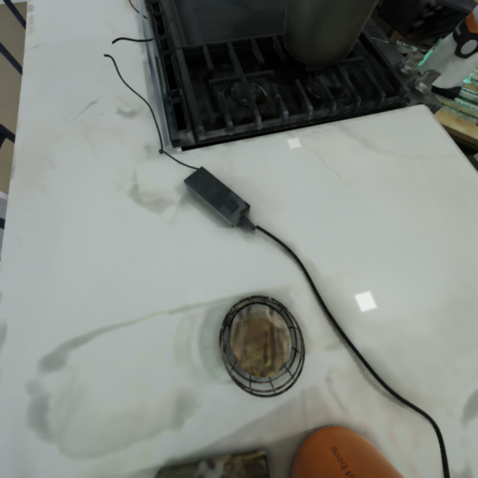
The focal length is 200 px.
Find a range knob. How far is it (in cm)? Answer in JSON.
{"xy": [424, 87], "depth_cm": 48.0}
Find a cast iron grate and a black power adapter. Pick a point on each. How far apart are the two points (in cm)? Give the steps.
Cast iron grate: at (377, 57), depth ≈ 49.3 cm
Black power adapter: at (217, 204), depth ≈ 34.4 cm
Gap in the image plane ≈ 54.4 cm
Depth gap = 49.3 − 34.4 = 14.9 cm
Total distance = √(gap in the image plane² + depth gap²) = √(54.4² + 14.9²) = 56.4 cm
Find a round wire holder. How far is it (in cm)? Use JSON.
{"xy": [222, 339], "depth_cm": 24.7}
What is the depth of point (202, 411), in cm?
27.6
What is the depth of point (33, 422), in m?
0.268
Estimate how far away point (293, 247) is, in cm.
35.6
